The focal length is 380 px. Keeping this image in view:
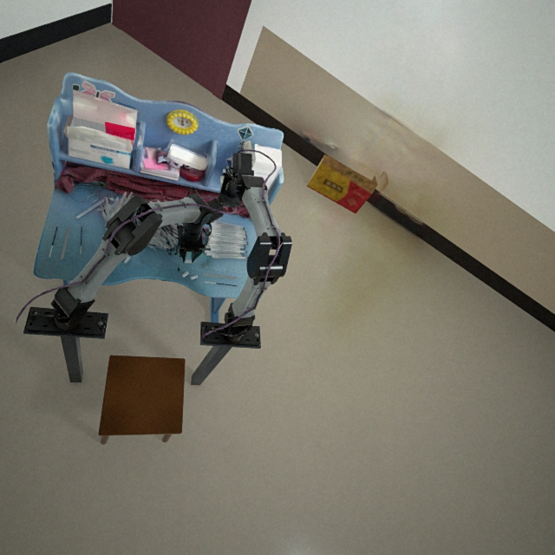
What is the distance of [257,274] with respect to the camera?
0.996m

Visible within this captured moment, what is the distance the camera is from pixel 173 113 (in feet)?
4.019

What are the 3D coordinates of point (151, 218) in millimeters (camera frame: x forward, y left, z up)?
(937, 310, 146)

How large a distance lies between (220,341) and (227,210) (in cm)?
56.2

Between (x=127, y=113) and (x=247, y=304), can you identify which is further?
(x=127, y=113)

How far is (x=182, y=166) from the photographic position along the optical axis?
137.2 cm

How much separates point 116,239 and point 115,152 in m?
0.440

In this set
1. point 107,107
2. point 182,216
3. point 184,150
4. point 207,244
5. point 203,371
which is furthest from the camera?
point 203,371

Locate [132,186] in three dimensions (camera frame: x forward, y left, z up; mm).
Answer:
(1371, 521, 328)

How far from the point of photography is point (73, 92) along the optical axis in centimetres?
115.2

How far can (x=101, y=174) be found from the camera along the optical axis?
1.325 meters

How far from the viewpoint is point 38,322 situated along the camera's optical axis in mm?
1089

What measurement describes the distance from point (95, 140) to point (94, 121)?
0.333 feet

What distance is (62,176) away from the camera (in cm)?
131.1

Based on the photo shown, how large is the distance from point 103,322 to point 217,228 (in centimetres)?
55.7

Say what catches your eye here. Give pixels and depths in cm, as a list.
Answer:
- face mask box [100,110]: 121.2 cm
- white rounded block [192,162]: 135.1 cm
- yellow round decoration [186,127]: 128.9 cm

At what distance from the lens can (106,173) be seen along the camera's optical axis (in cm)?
132.1
